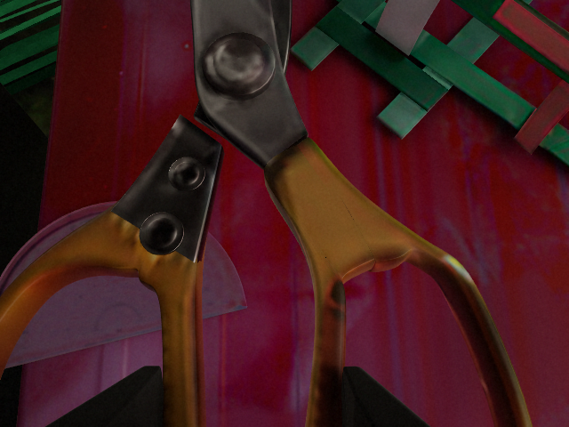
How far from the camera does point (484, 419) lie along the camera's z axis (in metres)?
0.234

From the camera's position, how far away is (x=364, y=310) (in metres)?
0.247

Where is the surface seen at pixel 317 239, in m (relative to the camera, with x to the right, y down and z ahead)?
(0.006, 0.005, 0.109)

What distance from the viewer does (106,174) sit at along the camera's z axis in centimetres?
26.6

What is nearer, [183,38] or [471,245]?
[471,245]

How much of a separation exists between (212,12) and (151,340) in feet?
0.507

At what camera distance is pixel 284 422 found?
0.234m

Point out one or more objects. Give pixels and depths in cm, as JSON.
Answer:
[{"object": "yellow handled scissors", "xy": [331, 245], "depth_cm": 10.8}]

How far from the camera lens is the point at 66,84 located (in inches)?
11.03

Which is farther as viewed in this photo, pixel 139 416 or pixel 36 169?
pixel 36 169

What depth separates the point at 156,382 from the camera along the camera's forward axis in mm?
95

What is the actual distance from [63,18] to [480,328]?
0.260m

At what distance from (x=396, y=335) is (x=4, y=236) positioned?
1.477 feet

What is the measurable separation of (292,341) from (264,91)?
5.70 inches

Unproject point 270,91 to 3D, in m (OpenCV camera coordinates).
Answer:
(-0.003, -0.024, 0.120)

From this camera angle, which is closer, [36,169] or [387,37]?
[387,37]

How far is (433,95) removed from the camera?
27.2 cm

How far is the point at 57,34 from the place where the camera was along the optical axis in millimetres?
834
